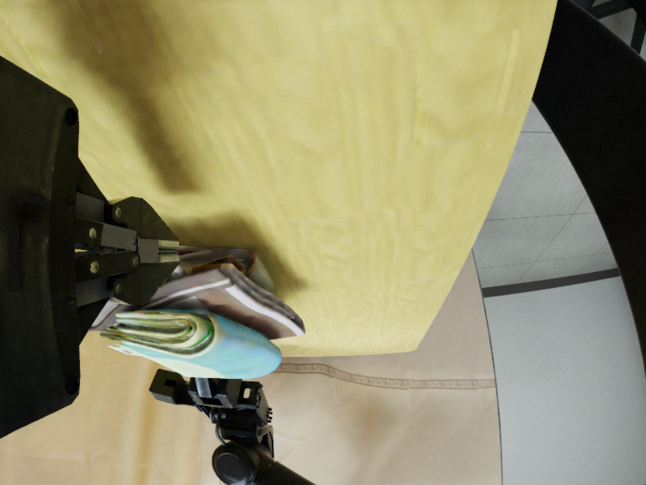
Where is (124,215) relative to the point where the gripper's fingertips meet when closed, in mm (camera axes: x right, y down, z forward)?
(11, -15, -45)

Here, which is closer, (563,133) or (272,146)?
(272,146)

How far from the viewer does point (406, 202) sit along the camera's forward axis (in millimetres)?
184

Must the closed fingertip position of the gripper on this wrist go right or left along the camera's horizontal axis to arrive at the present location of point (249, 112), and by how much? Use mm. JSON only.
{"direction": "right", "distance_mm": 57}

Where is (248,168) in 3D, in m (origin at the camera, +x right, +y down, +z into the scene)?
(-0.038, -0.038, 0.159)

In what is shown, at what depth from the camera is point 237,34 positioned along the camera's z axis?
96 mm

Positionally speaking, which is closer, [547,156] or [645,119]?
[645,119]

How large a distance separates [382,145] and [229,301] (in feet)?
0.421

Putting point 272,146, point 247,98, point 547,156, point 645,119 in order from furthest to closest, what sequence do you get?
point 547,156
point 645,119
point 272,146
point 247,98

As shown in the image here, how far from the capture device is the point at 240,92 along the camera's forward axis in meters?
0.119

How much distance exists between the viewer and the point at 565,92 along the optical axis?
0.265 meters

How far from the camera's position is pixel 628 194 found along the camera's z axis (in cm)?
19.5

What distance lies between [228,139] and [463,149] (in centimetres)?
11.4

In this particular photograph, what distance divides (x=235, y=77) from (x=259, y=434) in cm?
48.8

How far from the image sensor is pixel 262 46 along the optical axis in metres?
0.101

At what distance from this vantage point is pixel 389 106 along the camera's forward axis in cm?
12.6

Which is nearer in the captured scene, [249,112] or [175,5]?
[175,5]

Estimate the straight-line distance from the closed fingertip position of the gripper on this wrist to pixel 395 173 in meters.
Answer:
0.133

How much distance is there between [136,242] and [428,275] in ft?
0.767

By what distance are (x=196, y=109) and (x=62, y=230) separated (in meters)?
0.083

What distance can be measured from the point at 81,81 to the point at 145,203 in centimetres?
6.6

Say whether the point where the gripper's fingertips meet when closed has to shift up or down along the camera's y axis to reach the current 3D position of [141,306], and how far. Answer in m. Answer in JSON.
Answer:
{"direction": "down", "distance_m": 0.039}

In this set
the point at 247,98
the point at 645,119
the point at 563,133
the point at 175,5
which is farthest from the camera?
the point at 563,133

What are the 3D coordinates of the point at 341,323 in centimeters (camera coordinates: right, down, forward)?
(2.4, 10.4, 40.1)

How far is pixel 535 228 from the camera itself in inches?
61.26

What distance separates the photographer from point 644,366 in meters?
0.159

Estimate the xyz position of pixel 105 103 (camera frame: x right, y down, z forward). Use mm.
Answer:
(-100, -64, 115)
